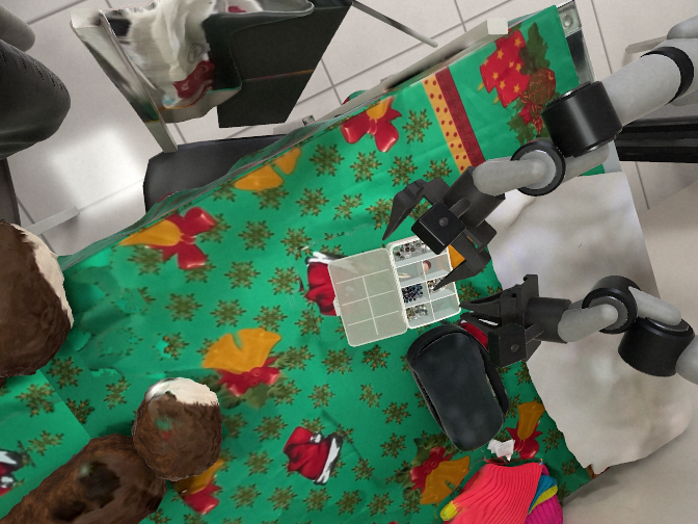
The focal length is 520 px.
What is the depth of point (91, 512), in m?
0.63
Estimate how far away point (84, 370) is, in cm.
70.1
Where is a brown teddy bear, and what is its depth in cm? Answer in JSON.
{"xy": [90, 512], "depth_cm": 62.9}
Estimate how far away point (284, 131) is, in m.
1.32
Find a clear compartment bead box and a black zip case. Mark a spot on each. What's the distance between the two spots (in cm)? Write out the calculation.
Clear compartment bead box: pixel (377, 304), depth ≈ 77.4 cm
Black zip case: pixel (454, 404), depth ≈ 81.0 cm
Difference in the image plane ≈ 20.3 cm
Depth difference = 81.0 − 77.4 = 3.6 cm
Total distance = √(difference in the image plane² + depth difference²) = √(20.3² + 3.6²) = 20.6 cm
